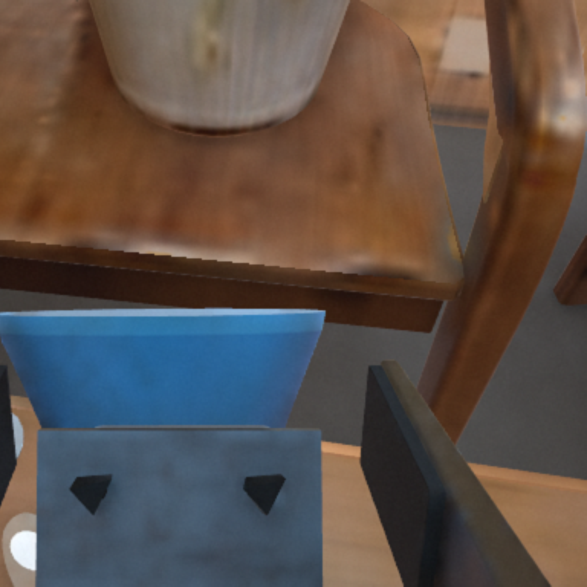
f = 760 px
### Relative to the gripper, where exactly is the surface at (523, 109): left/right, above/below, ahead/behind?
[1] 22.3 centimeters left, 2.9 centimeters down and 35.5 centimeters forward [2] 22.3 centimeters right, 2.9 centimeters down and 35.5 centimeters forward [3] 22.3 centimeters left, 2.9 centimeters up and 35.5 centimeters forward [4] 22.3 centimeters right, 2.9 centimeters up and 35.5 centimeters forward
4

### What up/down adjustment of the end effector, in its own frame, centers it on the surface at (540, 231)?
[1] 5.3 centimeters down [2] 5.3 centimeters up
1

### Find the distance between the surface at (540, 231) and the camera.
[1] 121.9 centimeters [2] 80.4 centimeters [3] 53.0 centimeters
3

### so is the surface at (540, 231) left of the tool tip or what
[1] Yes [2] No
2

